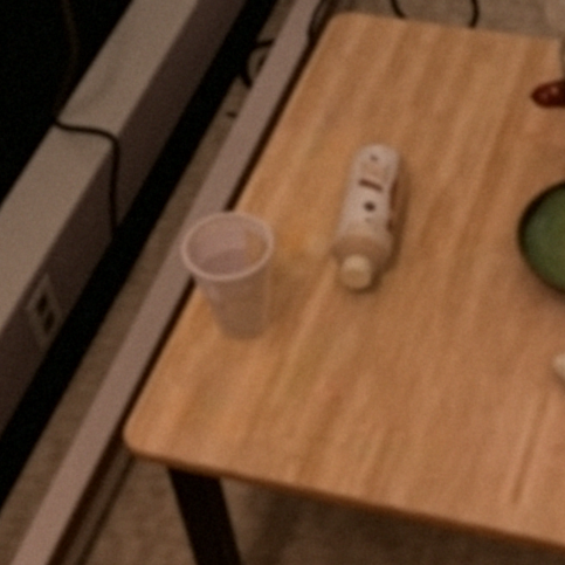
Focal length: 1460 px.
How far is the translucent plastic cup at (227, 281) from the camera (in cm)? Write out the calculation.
Actual size ≈ 14.6 cm
Edges: (227, 212), (227, 335)
Apparent size = 335 − 212 = 123 px
Depth = focal length × actual size ÷ apparent size = 1460 × 14.6 ÷ 123 = 173.3 cm
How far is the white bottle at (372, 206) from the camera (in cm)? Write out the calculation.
Actual size ≈ 6.7 cm
Edges: (343, 201), (397, 212)
Apparent size = √((397 − 343)² + (212 − 201)²) = 55 px
Depth = focal length × actual size ÷ apparent size = 1460 × 6.7 ÷ 55 = 177.9 cm
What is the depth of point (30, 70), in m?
2.238
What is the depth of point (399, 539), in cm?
206.7
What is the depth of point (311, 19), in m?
2.610
